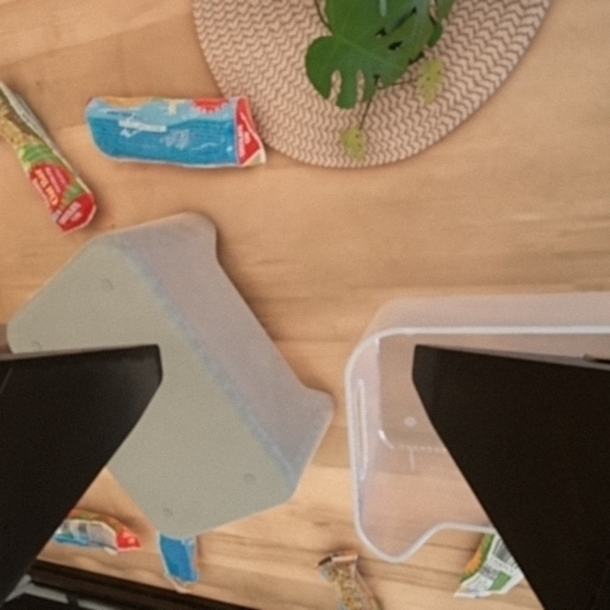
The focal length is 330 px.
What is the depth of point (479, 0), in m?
0.166
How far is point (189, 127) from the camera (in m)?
0.201
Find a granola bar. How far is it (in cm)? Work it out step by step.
Location: (58, 184)
Endpoints: (22, 164), (54, 145)
Span in pixels = √((54 - 22)² + (164 - 145)²) = 37 px
Physical span ≈ 2.7 cm
Distance = focal length · physical span / span in pixels = 330 · 2.7 / 37 = 24.1 cm
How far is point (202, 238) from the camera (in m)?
0.218
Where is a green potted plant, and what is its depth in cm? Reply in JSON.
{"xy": [361, 26], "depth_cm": 12.8}
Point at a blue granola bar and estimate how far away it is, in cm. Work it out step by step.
Location: (223, 120)
Endpoints: (174, 100), (175, 163)
Span in pixels = √((175 - 174)² + (163 - 100)²) = 63 px
Physical span ≈ 3.8 cm
Distance = focal length · physical span / span in pixels = 330 · 3.8 / 63 = 19.9 cm
